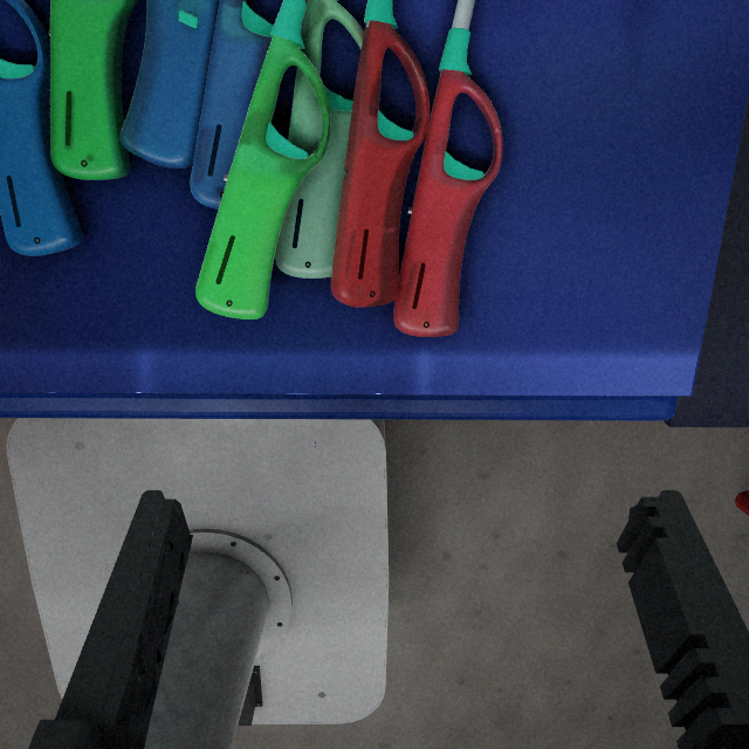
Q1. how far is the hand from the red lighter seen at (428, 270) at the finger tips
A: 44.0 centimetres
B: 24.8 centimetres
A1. B

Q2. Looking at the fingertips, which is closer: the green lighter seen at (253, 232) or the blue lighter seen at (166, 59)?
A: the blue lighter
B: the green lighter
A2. B

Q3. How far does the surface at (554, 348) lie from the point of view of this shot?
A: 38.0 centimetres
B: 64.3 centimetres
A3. A

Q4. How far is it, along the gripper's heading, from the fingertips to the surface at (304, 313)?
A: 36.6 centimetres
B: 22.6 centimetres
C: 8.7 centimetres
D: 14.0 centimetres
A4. B

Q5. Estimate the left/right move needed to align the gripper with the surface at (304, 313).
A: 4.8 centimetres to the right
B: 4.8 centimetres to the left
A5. B

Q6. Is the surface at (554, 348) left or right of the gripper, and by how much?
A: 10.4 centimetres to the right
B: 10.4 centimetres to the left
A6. A

